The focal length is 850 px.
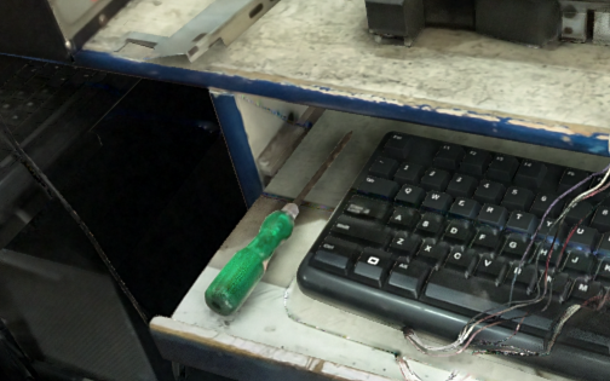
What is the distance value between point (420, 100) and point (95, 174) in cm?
52.0

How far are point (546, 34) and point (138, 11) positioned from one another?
0.310m

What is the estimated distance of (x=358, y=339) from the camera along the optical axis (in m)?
0.507

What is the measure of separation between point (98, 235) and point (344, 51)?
399 millimetres

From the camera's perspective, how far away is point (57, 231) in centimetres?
87.9

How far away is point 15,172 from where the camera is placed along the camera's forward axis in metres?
0.673

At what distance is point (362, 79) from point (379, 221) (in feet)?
0.303

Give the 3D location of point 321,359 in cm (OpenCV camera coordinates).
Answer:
(0.9, 9.8, 48.2)

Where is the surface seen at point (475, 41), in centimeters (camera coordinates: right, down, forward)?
(11.0, -9.5, 55.1)

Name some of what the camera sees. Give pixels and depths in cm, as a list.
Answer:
- green handled screwdriver (245, 278): 53.7 cm

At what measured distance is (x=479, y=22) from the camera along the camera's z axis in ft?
1.799

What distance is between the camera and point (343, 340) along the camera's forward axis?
1.669 feet

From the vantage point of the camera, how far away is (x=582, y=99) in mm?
487

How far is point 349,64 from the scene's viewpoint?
0.558m

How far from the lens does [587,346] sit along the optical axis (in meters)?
0.460
